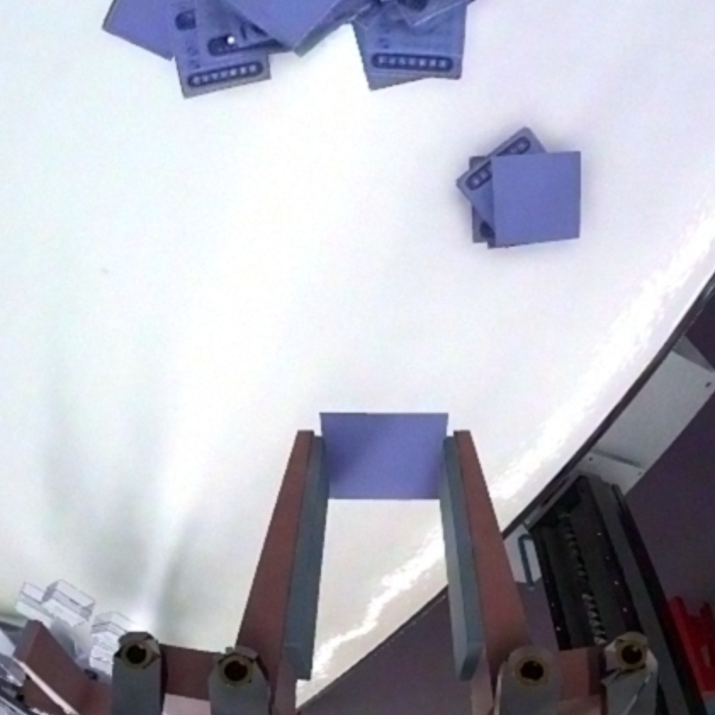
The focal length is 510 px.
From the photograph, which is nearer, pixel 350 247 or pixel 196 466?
pixel 350 247

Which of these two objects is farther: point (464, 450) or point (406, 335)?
point (406, 335)

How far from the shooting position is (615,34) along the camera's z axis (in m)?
0.134

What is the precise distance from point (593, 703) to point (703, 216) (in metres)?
0.182

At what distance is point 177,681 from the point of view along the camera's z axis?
0.074 m

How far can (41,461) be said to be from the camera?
0.262 m

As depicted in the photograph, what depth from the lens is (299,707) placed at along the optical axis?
0.469 m

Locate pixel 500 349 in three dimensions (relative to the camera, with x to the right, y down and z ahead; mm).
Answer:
(59, -3, 206)

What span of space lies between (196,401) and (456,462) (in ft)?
0.476

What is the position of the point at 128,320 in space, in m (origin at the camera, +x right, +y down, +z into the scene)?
(-0.099, -0.015, 0.206)

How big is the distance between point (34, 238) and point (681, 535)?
1971 millimetres

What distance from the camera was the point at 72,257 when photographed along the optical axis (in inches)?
7.49

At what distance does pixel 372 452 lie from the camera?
13.2 centimetres

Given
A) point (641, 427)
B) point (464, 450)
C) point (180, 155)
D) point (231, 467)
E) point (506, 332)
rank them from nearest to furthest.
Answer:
point (464, 450)
point (180, 155)
point (506, 332)
point (231, 467)
point (641, 427)

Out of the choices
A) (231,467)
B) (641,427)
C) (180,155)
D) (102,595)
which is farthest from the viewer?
(641,427)

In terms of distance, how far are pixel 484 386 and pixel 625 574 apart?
1.618 feet

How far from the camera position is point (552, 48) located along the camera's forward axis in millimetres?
140

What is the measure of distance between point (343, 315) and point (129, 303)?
91 millimetres

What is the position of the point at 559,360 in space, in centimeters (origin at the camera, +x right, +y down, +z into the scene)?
(8.7, 0.2, 20.8)

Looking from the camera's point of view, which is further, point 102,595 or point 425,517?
point 102,595

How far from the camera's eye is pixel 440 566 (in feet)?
0.961

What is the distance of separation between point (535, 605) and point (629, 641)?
1982 mm

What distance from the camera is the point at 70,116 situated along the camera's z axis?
15.8 cm
